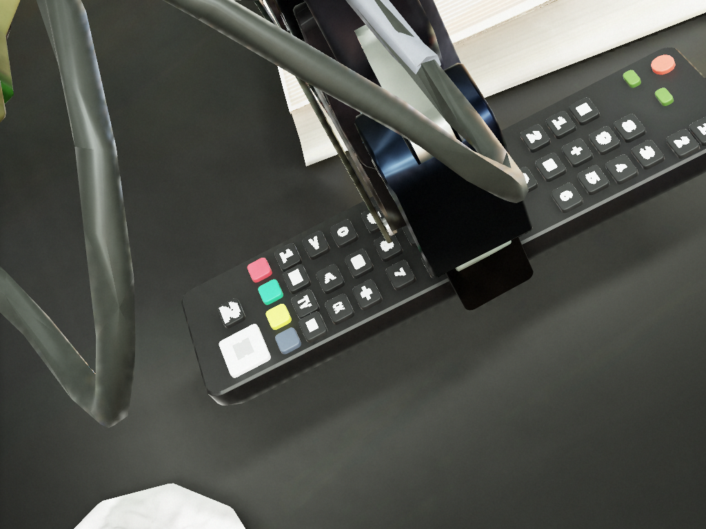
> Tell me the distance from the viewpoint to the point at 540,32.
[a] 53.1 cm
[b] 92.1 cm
[a]
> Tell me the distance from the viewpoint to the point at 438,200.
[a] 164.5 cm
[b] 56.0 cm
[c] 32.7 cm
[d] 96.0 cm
[c]
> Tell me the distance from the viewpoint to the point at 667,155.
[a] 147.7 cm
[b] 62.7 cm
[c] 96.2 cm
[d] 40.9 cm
[d]
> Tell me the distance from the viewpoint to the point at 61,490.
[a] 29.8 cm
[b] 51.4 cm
[b]
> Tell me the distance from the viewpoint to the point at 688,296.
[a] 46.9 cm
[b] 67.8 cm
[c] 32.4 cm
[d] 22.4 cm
[a]
